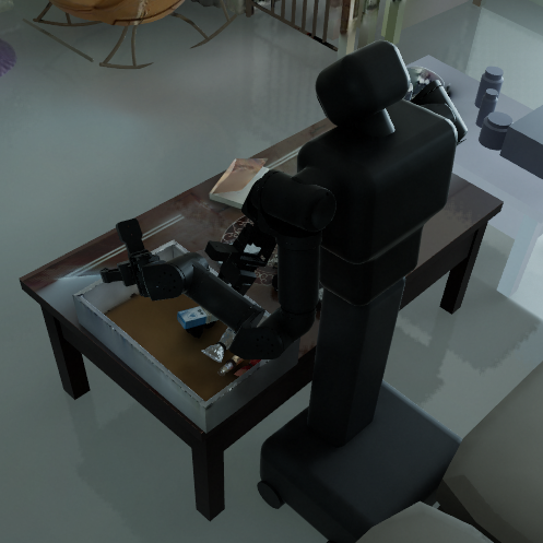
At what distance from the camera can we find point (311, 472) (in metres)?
2.04

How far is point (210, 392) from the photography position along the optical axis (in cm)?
190.4

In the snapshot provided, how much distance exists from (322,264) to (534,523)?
2.721 feet

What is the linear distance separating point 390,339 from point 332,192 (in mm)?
597

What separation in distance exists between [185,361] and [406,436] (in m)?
0.69

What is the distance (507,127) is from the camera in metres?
2.88

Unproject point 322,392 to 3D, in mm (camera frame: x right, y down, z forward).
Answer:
(138, 328, 2010)

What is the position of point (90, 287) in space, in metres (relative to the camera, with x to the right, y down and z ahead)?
(-0.469, 0.048, 2.022)

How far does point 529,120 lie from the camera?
2.86 meters

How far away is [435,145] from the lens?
1551 mm

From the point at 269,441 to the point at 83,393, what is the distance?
733 millimetres

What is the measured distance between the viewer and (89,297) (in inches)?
79.88

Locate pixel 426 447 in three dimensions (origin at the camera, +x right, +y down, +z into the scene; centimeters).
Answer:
(45.1, 51.0, 211.6)

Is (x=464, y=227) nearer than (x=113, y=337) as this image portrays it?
No

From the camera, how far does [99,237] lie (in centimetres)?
233.2

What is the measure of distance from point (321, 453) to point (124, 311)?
675 mm

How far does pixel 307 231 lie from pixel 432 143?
0.32 meters

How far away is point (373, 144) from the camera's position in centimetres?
151.2

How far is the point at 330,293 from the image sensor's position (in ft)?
5.84
